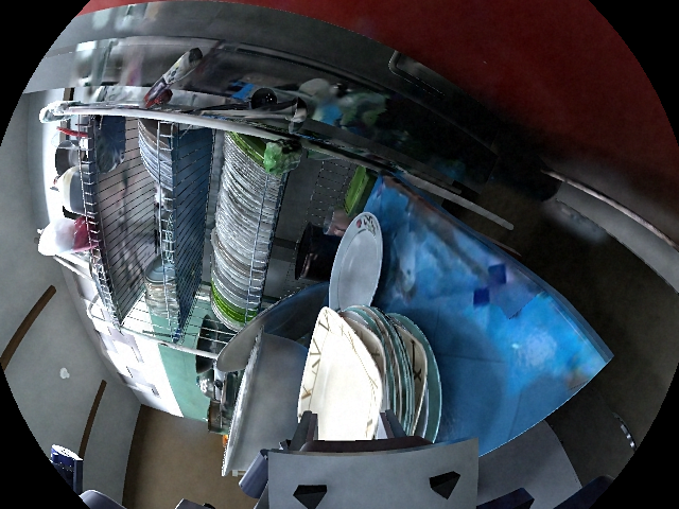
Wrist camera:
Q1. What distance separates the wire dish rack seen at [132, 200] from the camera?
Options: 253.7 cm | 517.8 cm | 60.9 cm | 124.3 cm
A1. 60.9 cm

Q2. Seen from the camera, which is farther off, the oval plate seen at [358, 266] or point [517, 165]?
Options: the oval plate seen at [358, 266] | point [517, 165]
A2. point [517, 165]

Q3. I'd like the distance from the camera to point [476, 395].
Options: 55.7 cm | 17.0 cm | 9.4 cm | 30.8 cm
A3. 17.0 cm

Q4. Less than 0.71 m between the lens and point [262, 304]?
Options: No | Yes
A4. No

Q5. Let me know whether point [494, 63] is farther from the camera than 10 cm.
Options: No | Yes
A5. Yes

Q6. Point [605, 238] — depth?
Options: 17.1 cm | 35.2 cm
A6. 35.2 cm

